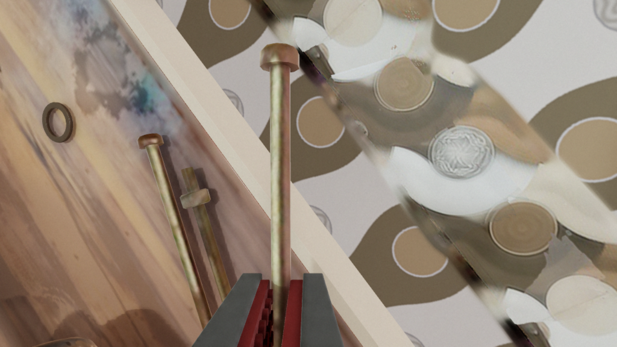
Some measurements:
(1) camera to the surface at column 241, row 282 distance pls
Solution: 6.3 cm
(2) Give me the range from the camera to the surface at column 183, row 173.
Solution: 10.3 cm
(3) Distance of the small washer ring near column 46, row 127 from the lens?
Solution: 12.8 cm
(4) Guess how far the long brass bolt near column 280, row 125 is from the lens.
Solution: 6.1 cm
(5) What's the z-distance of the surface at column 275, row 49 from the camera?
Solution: 5.8 cm
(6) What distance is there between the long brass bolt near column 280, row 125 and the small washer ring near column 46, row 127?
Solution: 13.2 cm
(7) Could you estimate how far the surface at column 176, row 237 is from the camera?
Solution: 10.8 cm
